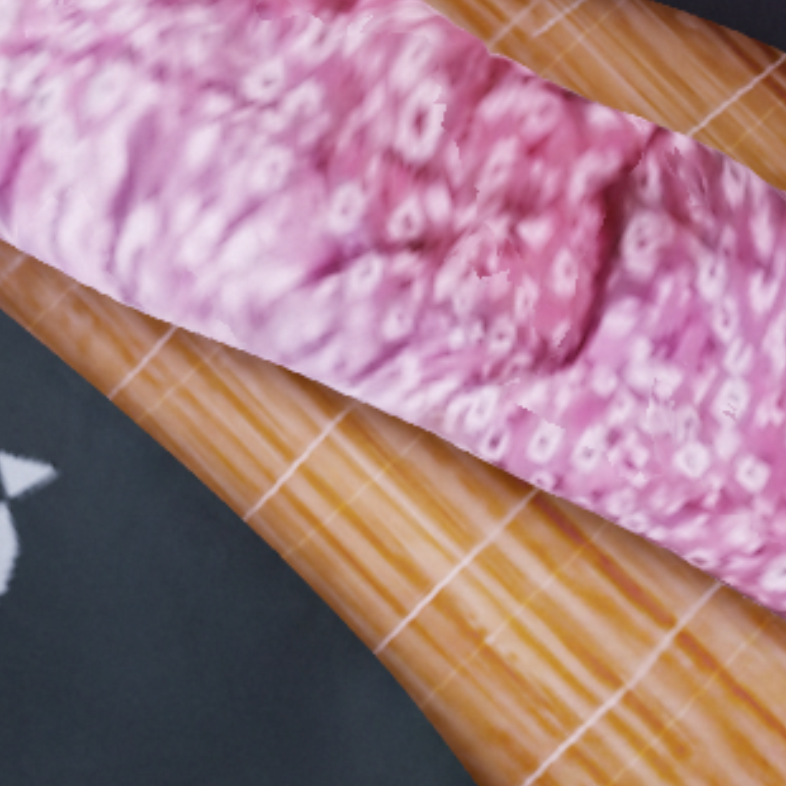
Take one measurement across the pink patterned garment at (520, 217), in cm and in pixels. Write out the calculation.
Physical size ≈ 11.1 cm
Endpoints: (417, 425), (581, 96)
Apparent size = √((581 − 417)² + (425 − 96)²) = 368 px
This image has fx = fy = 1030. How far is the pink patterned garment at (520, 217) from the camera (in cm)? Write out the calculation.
Depth = focal length × physical size ÷ apparent size = 1030 × 11.1 ÷ 368 = 31.1 cm
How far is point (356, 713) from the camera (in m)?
0.307
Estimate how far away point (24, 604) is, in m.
0.315
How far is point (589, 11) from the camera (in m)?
0.359
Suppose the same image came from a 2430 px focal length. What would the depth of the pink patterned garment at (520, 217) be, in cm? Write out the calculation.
Depth = focal length × physical size ÷ apparent size = 2430 × 11.1 ÷ 368 = 73.3 cm
